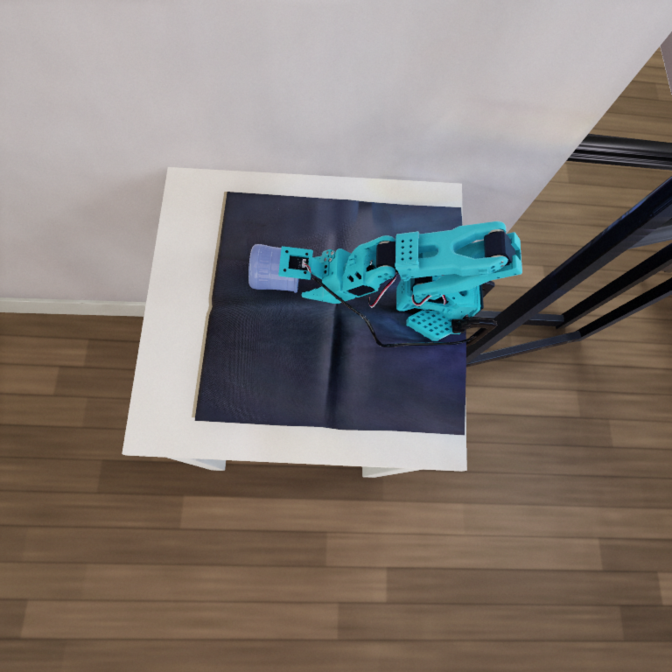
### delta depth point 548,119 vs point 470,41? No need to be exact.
The gap is 13 centimeters.

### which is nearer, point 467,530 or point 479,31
That would be point 479,31.

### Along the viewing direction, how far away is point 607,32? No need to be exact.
The depth is 59 centimeters.

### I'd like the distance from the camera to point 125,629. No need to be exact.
That's 124 centimeters.

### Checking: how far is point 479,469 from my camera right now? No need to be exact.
Point 479,469 sits about 145 centimeters away.

